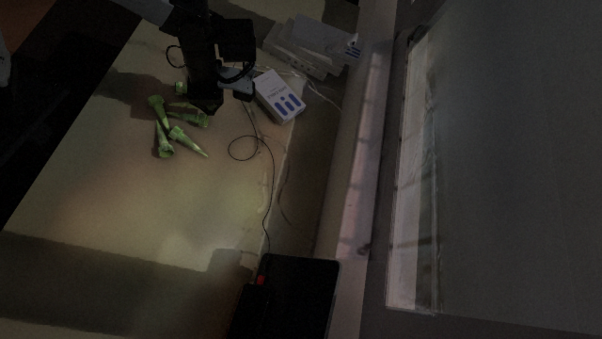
quick q: point (315, 235) under 300 mm from the cam? Answer yes or no.
No

How do point (227, 48) and the white box @ (269, 97) compare, which is closer to the camera? Answer in a sentence.
When point (227, 48) and the white box @ (269, 97) are compared by distance to the camera, the closer is point (227, 48).

please estimate depth for the black tablet @ (299, 291)
Measure in millimeters. Answer in a sentence.
Relative to the camera, the black tablet @ (299, 291) sits at a depth of 498 mm.

I'd like the distance from the camera to point (262, 8). Measure in millimeters. Answer in a sentence.
The depth of point (262, 8) is 907 mm.

Given point (124, 304) and point (180, 52), return the one closer to the camera. Answer in a sentence.
Of point (124, 304) and point (180, 52), the lower depth value goes to point (124, 304).

i need the depth for point (12, 121)
Measure in millimeters. Answer in a sentence.
The depth of point (12, 121) is 572 mm.

If I'm looking through this camera, how far away is point (253, 214) in millimeters? Answer in a sentence.
The camera depth at point (253, 214) is 684 mm.

